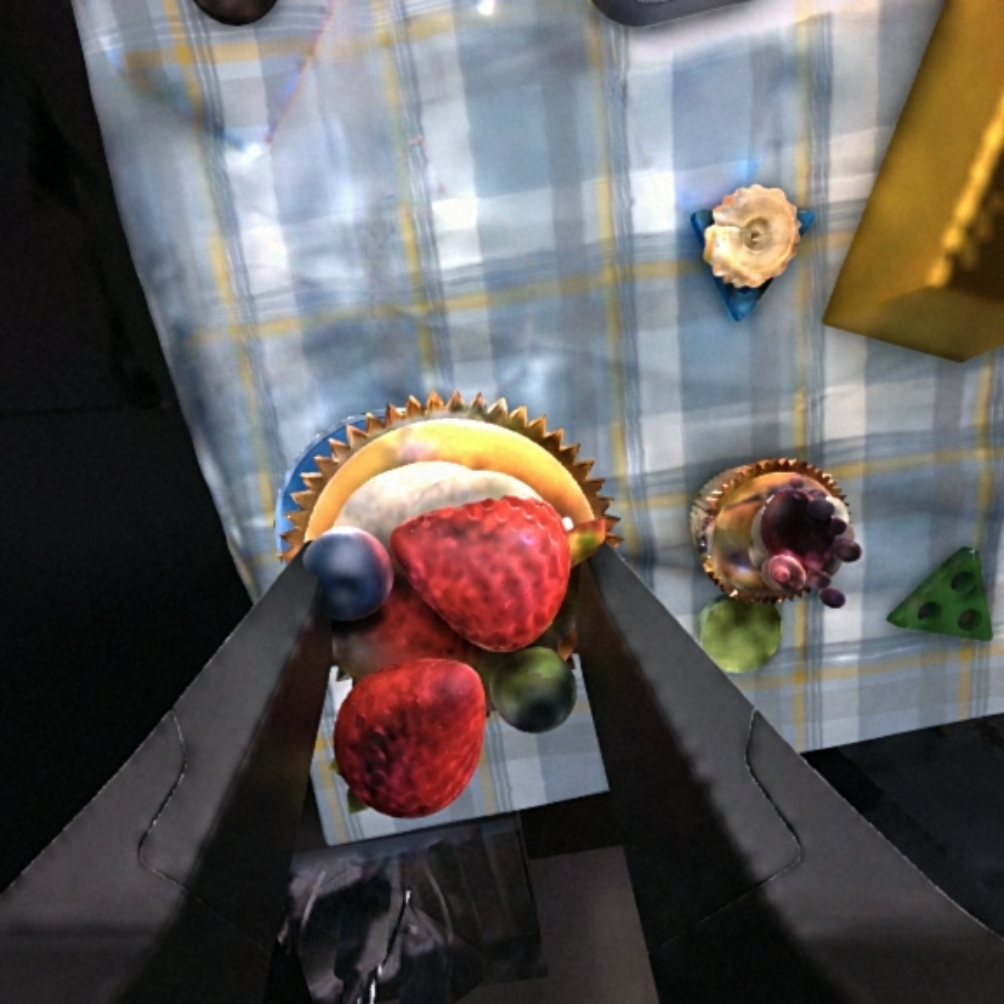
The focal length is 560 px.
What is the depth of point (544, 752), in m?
0.315
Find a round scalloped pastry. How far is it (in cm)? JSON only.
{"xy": [739, 229], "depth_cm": 24.2}
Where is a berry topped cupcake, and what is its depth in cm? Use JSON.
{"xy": [743, 549], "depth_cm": 24.6}
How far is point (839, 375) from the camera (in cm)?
26.9
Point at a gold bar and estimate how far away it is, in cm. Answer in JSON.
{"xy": [947, 213], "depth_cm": 21.7}
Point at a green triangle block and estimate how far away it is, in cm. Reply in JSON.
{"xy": [949, 598], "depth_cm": 28.7}
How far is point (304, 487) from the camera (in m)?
0.198
